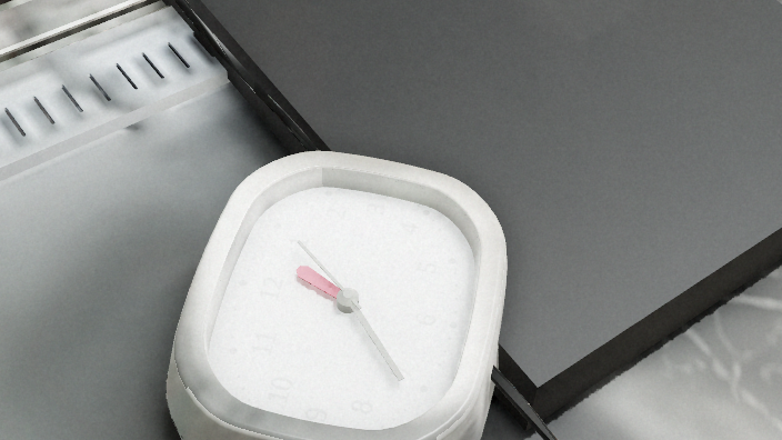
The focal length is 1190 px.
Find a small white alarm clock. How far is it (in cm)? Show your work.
Location: (367, 323)
Opposite edges: (181, 312), (497, 342)
Size in the image = √((497 - 181)² + (342 - 312)²) = 317 px
Actual size ≈ 9.1 cm
Depth = focal length × actual size / size in the image = 1190 × 9.1 / 317 = 34.2 cm
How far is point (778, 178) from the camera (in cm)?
41.6
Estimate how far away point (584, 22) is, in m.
0.46
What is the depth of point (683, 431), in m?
0.38
